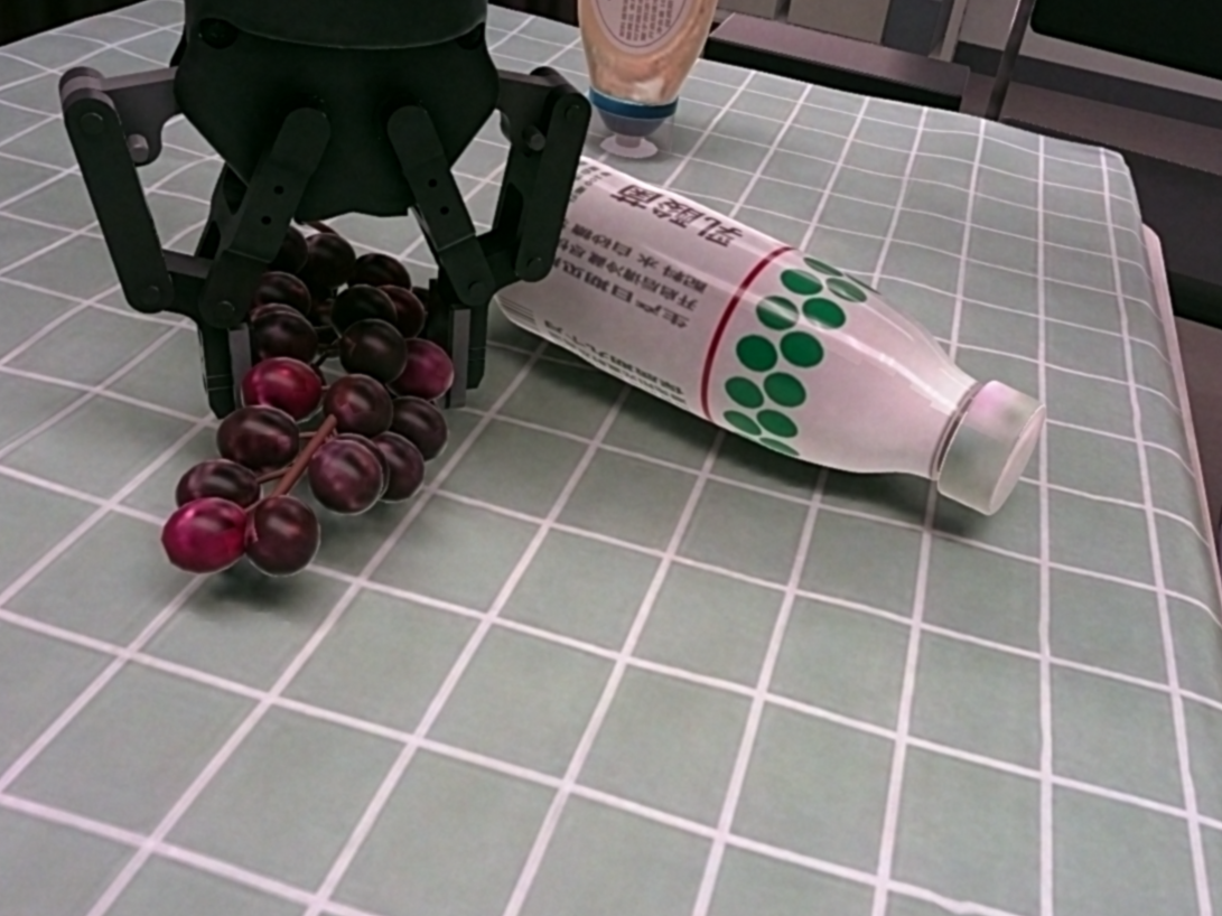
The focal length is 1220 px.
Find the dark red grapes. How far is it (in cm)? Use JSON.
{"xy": [400, 411], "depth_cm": 35.4}
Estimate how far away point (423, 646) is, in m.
0.32
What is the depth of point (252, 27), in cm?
28.4
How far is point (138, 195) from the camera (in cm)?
30.7
